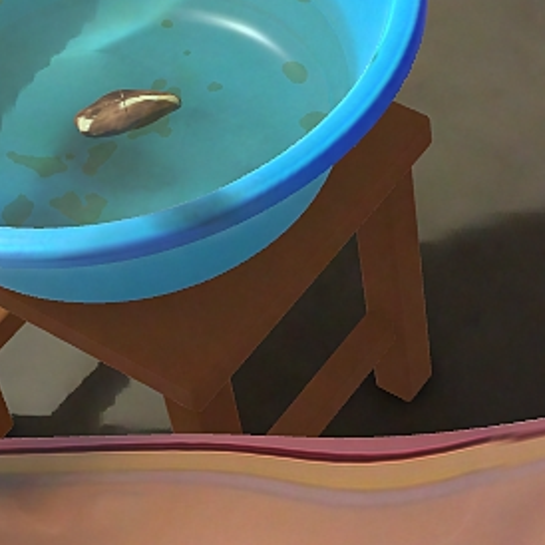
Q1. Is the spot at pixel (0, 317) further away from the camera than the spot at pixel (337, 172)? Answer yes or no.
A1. yes

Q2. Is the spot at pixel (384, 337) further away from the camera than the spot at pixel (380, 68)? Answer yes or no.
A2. yes

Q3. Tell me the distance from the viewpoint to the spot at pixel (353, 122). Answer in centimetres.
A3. 100.9 cm

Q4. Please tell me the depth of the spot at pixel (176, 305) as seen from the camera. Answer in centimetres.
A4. 111.8 cm

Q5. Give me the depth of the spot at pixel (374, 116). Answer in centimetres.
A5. 102.0 cm

